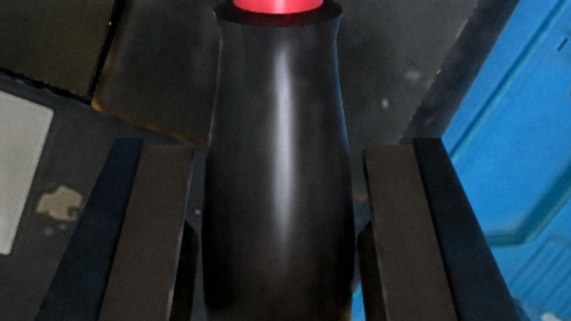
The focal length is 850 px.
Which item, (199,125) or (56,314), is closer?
(56,314)

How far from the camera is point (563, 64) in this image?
251 millimetres

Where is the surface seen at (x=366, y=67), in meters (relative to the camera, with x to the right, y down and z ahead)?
(0.021, -0.024, 0.218)

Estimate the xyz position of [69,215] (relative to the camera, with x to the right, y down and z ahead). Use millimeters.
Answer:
(-62, 16, 244)

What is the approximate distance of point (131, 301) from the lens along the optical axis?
0.327 ft

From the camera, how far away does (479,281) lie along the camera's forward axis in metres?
0.102

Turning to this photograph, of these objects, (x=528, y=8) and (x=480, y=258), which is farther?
(x=528, y=8)

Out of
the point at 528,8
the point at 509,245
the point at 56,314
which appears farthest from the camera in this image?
the point at 509,245

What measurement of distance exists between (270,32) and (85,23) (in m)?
0.120

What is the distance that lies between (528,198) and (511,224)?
0.036 ft

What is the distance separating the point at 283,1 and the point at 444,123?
13.5 centimetres

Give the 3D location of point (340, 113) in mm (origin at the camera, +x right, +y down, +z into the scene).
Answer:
(7, -6, 114)

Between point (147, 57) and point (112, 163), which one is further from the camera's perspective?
point (147, 57)

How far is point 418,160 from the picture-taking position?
12.5cm

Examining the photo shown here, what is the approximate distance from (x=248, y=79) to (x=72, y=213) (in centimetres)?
14.9

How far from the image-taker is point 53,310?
97mm

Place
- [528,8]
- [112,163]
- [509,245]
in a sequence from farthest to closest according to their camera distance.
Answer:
[509,245] → [528,8] → [112,163]

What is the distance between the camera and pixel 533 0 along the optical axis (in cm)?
24.2

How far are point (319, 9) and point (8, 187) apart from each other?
0.158m

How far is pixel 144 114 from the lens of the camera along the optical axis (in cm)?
22.5

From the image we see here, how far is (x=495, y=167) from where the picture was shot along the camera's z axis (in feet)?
0.880

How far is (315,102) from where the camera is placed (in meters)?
0.109

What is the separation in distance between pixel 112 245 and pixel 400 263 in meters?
0.036
